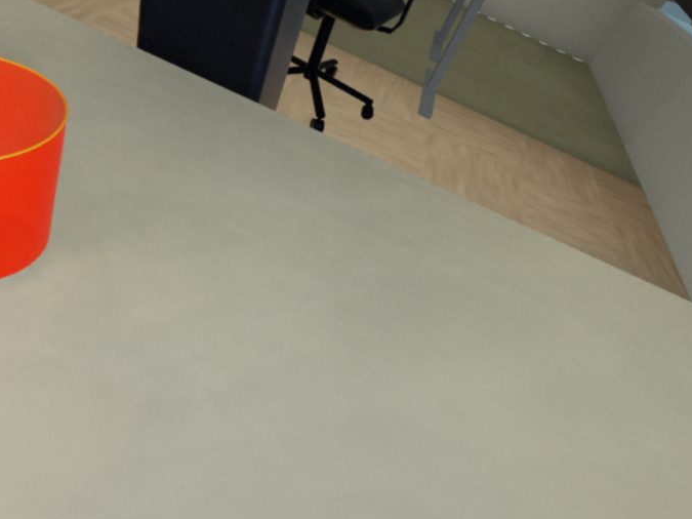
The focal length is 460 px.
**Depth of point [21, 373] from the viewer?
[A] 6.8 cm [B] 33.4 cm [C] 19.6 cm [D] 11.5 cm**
C

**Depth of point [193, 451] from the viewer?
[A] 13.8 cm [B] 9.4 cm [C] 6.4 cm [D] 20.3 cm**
D

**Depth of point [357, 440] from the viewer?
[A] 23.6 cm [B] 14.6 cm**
A

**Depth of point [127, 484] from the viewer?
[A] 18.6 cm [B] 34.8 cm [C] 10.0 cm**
A

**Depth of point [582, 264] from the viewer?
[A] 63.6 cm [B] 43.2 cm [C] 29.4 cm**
B

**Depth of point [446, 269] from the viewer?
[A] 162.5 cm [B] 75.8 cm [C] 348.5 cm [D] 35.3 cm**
D

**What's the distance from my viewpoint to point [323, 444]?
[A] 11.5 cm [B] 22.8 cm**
B

